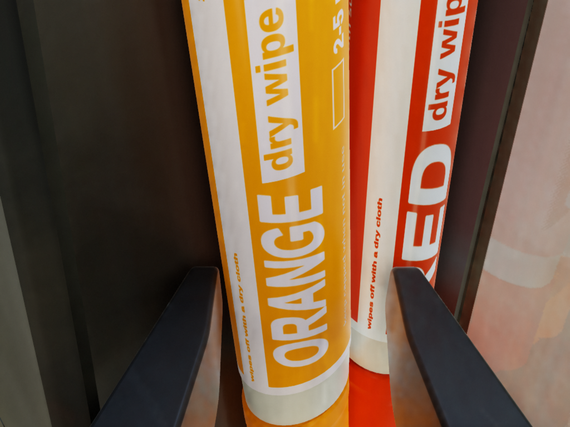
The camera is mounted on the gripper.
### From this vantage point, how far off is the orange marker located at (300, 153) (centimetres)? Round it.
8 cm

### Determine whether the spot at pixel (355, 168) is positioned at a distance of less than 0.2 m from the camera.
yes

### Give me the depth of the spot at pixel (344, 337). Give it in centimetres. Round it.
11 cm

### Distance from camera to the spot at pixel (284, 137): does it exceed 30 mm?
yes

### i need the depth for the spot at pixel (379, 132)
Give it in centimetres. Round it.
9 cm

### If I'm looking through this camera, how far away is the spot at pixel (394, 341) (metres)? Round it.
0.10 m

